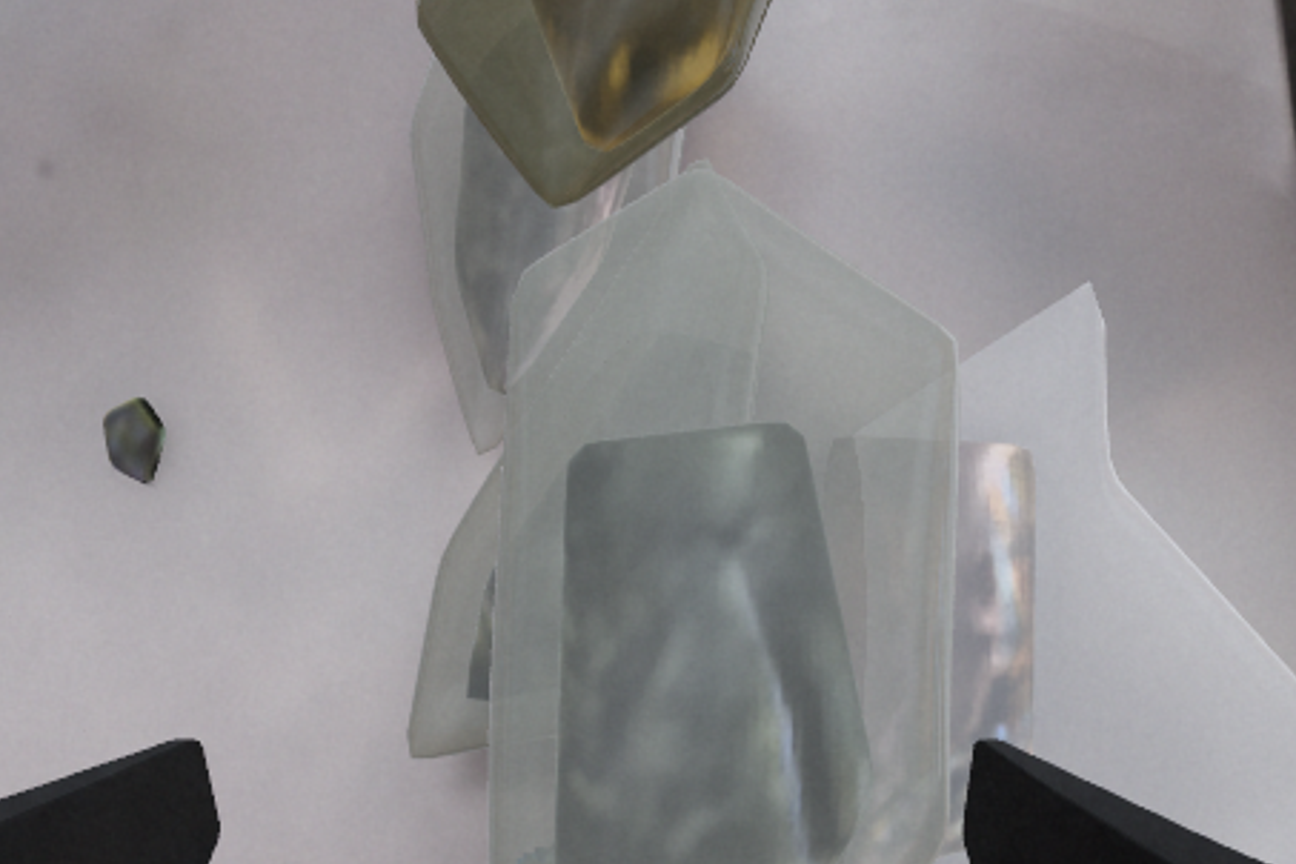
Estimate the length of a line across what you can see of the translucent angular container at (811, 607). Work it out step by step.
Real size ~ 7.6 cm
Edges: (489, 684), (949, 697)
Size in the image = sqrt((949 - 489)**2 + (697 - 684)**2) = 460 px
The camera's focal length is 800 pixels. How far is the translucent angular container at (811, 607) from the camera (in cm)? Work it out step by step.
Depth = focal length * real size / size in the image = 800 * 7.6 / 460 = 13.2 cm
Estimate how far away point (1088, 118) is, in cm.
20.1
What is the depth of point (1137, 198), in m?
0.20
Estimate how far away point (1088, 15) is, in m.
0.20
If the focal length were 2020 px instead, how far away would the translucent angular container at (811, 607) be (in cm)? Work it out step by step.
Depth = focal length * real size / size in the image = 2020 * 7.6 / 460 = 33.4 cm
